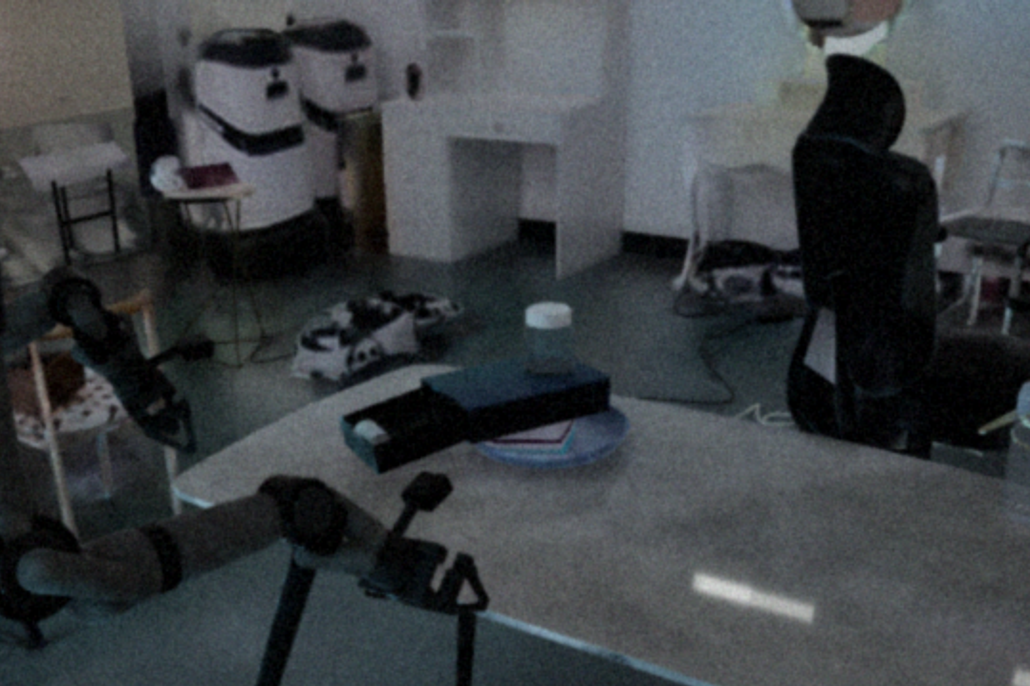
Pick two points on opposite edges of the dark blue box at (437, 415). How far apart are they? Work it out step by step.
Real size ≈ 40.0 cm
Edges: (343, 442), (598, 370)
Apparent size = √((598 − 343)² + (442 − 370)²) = 265 px
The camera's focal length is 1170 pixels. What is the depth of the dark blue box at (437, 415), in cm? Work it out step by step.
Depth = focal length × real size ÷ apparent size = 1170 × 40.0 ÷ 265 = 176.6 cm
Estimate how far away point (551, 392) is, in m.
1.717
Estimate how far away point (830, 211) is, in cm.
265.2
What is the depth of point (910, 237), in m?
2.397
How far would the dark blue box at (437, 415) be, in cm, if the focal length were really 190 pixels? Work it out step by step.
Depth = focal length × real size ÷ apparent size = 190 × 40.0 ÷ 265 = 28.7 cm
